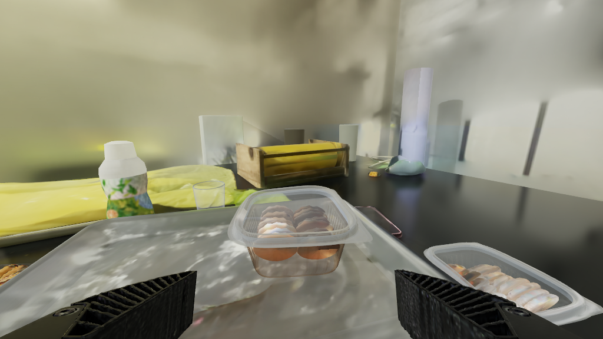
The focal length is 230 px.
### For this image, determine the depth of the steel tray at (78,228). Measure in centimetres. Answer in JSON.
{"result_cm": 49.5}

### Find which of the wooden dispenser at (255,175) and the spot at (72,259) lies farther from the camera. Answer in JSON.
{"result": "wooden dispenser at (255,175)"}

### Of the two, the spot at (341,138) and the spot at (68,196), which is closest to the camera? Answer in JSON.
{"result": "spot at (68,196)"}

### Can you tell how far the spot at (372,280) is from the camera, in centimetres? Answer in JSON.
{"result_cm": 20.4}

